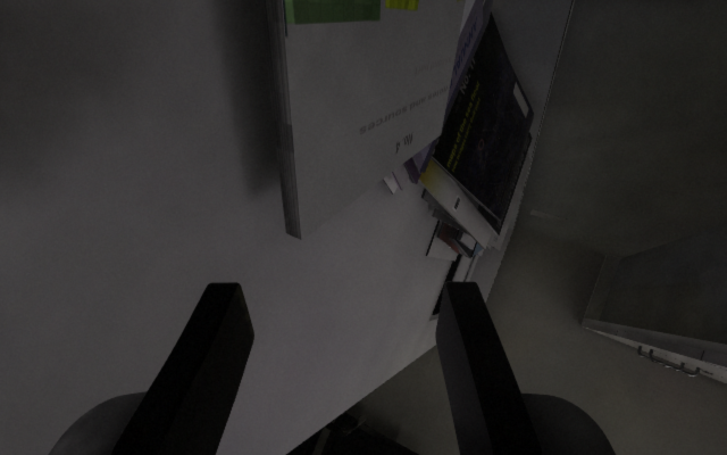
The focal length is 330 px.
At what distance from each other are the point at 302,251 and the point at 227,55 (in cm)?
14.1

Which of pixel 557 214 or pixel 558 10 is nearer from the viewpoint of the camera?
pixel 558 10

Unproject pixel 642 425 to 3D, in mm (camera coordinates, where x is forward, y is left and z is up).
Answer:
(1253, -1068, -759)

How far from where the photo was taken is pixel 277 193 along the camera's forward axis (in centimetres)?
20.4

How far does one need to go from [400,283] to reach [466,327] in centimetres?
45.9

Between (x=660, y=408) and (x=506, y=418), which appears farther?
(x=660, y=408)

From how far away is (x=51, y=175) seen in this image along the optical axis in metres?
0.11

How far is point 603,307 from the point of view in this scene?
53.33 inches

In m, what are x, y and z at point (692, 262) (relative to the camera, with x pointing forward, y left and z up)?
(0.824, -0.828, -0.087)

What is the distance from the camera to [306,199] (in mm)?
161

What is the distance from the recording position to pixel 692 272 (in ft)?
2.65

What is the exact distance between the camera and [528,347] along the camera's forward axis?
144.1 cm

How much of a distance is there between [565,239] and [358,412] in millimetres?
1282

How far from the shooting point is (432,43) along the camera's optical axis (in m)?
0.23

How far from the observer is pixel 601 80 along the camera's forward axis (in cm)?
48.7

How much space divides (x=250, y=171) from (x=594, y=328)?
141.4 cm

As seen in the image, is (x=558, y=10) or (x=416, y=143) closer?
(x=416, y=143)
